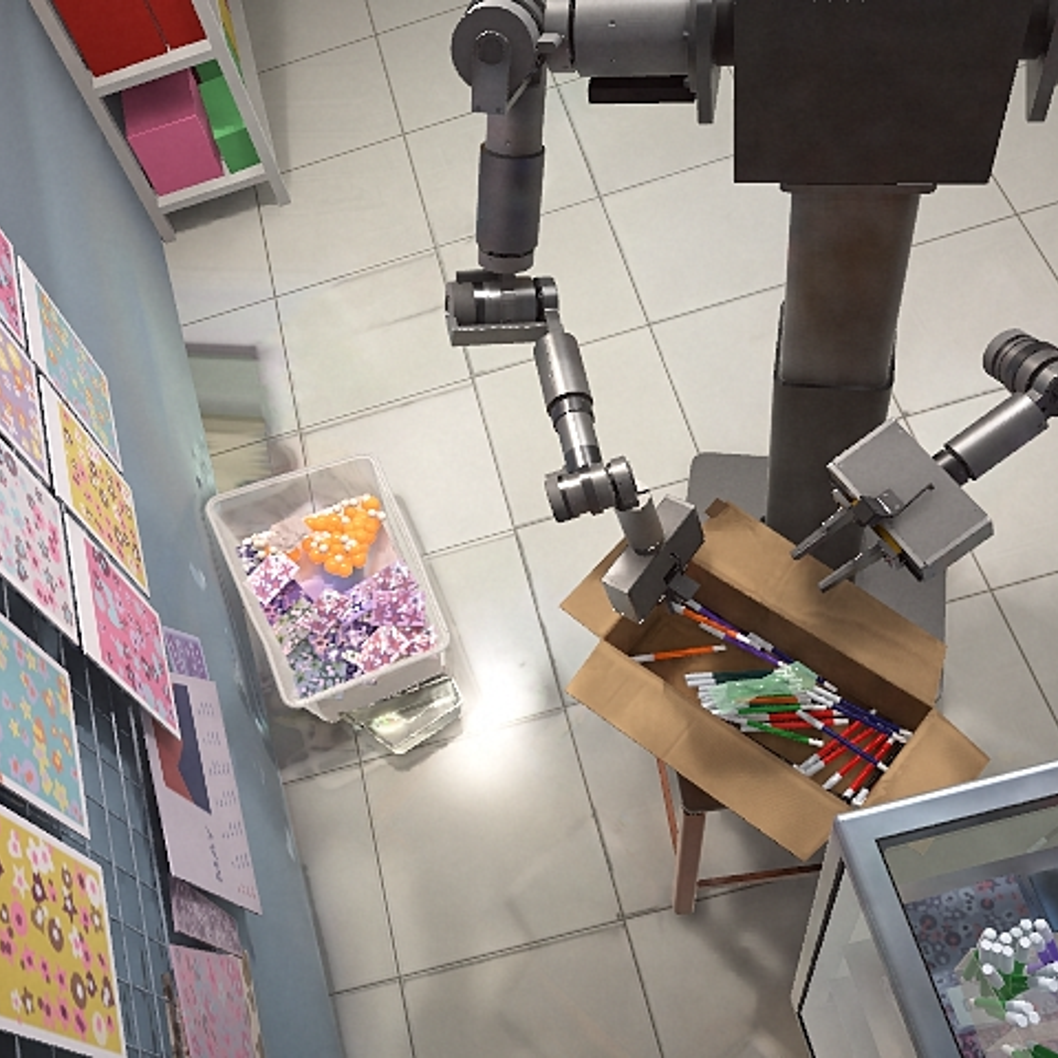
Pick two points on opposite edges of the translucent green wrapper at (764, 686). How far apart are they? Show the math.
Real span ≈ 15.2 cm
Edge pixels: (714, 700), (815, 673)
Span in the image = √((815 - 714)² + (700 - 673)²) = 105 px
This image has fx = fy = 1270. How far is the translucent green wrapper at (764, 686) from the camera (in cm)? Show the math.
Distance from the camera = focal length · real span / span in the image = 1270 · 15.2 / 105 = 183.8 cm
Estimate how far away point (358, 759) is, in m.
2.451
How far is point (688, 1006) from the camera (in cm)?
210.8
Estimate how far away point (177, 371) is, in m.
2.861
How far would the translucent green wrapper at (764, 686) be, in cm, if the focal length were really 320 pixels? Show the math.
Distance from the camera = focal length · real span / span in the image = 320 · 15.2 / 105 = 46.3 cm
